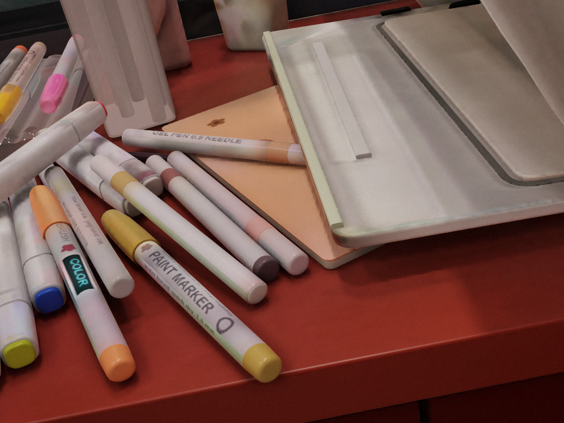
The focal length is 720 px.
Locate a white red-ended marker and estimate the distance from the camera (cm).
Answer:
[88, 116], 38.7 cm

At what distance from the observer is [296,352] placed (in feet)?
0.818

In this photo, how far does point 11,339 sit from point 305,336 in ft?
0.347

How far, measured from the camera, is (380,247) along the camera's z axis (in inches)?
11.57

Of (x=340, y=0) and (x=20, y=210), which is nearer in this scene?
(x=20, y=210)

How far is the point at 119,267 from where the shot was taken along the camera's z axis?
27.9cm

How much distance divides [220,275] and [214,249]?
0.013 metres

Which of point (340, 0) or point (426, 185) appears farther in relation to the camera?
point (340, 0)

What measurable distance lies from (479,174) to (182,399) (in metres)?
0.145

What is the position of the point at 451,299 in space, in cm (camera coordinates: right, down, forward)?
(6.1, 3.2, 25.9)

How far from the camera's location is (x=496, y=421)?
0.267 m

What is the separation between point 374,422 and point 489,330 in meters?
0.055

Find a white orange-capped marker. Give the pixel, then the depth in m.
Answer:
(98, 318), 0.263 m

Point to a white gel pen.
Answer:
[202, 143]

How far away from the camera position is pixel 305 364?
244 millimetres

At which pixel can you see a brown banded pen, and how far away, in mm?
[199,202], 331 mm

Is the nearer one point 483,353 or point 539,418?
point 483,353

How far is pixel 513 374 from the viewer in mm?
251

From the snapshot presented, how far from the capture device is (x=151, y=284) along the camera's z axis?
0.300 meters

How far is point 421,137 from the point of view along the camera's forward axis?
1.063ft

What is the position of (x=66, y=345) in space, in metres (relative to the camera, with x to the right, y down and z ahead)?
(-0.082, 0.051, 0.275)
